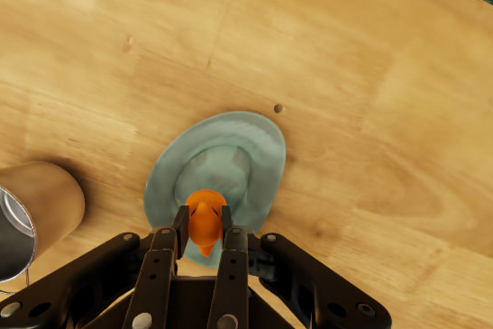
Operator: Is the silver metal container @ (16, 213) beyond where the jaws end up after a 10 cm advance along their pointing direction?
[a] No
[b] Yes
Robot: a
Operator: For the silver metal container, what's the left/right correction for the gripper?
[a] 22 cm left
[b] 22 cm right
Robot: a
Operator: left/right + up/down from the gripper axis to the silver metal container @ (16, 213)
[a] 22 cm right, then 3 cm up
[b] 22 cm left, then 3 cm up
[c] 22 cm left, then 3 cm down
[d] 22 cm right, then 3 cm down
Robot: c
